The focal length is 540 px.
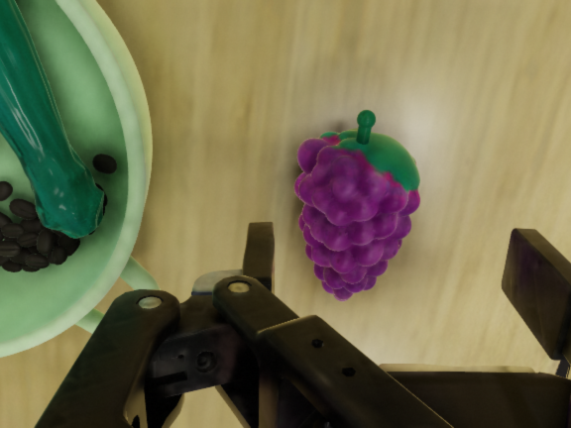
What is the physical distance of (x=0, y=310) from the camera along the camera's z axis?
0.217 m

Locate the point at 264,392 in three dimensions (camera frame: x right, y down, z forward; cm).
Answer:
(-0.4, 3.4, 10.2)

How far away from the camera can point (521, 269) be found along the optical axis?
6.01 inches

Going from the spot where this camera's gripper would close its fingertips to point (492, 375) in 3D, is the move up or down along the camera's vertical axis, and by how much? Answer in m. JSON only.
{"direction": "down", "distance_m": 0.021}

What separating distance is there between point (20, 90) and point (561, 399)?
0.602ft

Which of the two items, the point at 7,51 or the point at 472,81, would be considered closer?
the point at 7,51

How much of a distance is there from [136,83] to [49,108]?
0.041 metres

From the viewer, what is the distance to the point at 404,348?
264mm

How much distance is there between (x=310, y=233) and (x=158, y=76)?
0.085 metres

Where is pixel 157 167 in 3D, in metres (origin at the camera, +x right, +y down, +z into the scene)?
(-0.054, -0.019, 0.227)

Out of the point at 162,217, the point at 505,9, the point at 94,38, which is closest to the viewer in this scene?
the point at 94,38

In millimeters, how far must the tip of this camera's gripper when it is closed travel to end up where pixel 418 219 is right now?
70

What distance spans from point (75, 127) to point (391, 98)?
0.127 metres

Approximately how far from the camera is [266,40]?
0.207m

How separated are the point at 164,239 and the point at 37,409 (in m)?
0.118

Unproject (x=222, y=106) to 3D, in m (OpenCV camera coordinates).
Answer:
(-0.025, -0.043, 0.217)

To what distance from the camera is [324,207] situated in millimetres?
192

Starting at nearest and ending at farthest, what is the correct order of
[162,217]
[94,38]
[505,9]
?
[94,38] → [505,9] → [162,217]

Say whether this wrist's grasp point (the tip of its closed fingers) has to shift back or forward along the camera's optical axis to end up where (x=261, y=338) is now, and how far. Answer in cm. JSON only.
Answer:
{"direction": "back", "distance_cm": 7.4}

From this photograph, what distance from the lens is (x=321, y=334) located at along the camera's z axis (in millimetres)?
96

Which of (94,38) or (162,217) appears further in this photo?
(162,217)

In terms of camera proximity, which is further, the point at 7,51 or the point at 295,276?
the point at 295,276

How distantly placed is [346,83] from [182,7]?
6.9 cm

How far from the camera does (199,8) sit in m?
0.203

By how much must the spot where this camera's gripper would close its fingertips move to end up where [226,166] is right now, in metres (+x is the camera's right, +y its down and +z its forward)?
(-0.057, -0.029, 0.054)

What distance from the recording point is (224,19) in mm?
204

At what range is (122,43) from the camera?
0.181m
